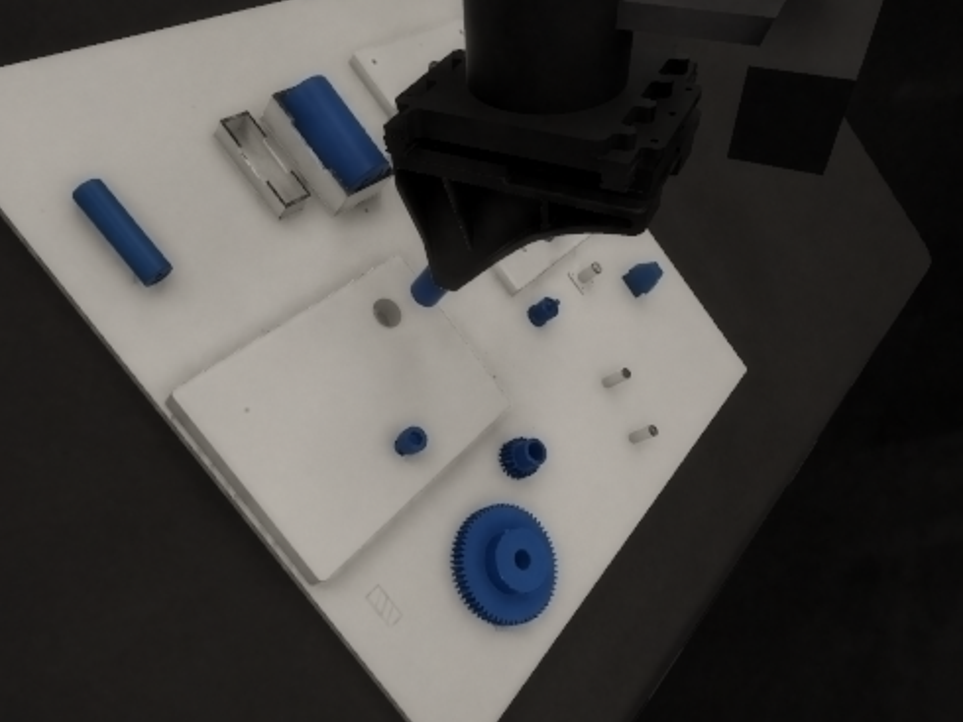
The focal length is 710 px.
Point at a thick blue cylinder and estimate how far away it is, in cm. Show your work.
Location: (327, 136)
Edges: (312, 150), (355, 118)
Size in pixels = sqrt((355 - 312)^2 + (150 - 118)^2) = 54 px
Real size: about 2.9 cm
Depth = focal length * real size / size in pixels = 710 * 2.9 / 54 = 38.1 cm
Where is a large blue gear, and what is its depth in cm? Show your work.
Location: (498, 569)
Edges: (485, 507), (523, 623)
Size in pixels = sqrt((523 - 485)^2 + (623 - 507)^2) = 122 px
Real size: about 6.2 cm
Depth = focal length * real size / size in pixels = 710 * 6.2 / 122 = 36.1 cm
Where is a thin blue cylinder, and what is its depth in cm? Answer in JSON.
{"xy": [130, 235], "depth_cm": 31.4}
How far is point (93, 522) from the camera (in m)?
0.289
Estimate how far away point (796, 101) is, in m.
0.179
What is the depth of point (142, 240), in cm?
31.6
